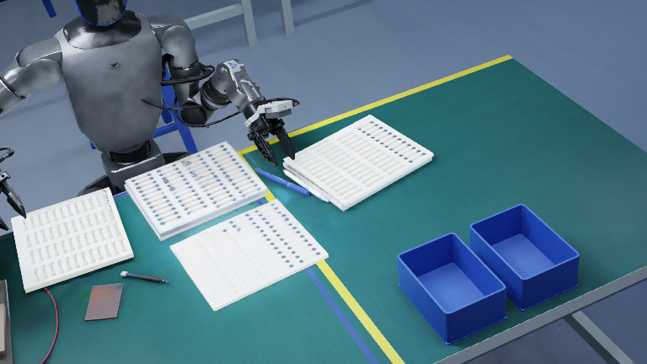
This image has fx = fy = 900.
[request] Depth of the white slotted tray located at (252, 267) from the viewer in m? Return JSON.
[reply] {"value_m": 1.71}
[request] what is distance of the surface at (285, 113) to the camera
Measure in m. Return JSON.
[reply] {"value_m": 1.85}
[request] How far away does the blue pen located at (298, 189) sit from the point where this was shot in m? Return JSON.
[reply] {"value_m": 1.88}
